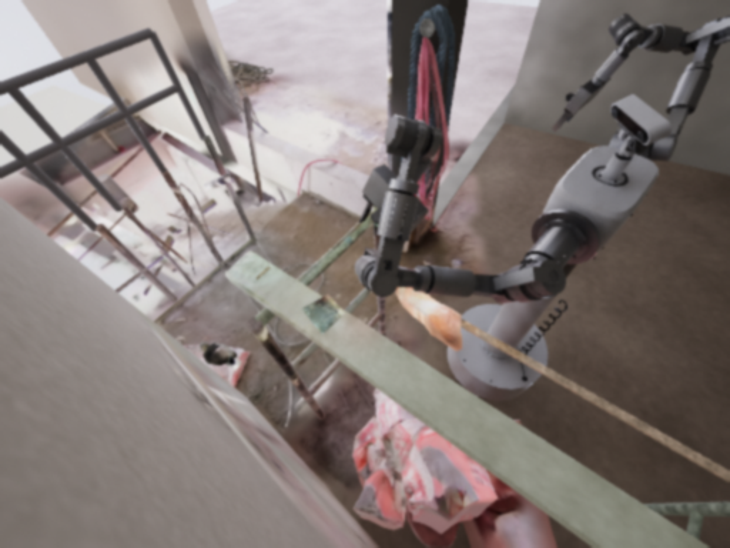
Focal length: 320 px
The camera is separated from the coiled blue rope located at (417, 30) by 1.40 m.
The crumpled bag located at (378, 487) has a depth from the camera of 1.19 m.
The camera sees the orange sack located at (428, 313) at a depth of 1.38 m.
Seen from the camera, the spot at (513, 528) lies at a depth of 1.15 m.
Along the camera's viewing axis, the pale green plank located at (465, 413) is 0.72 m out.
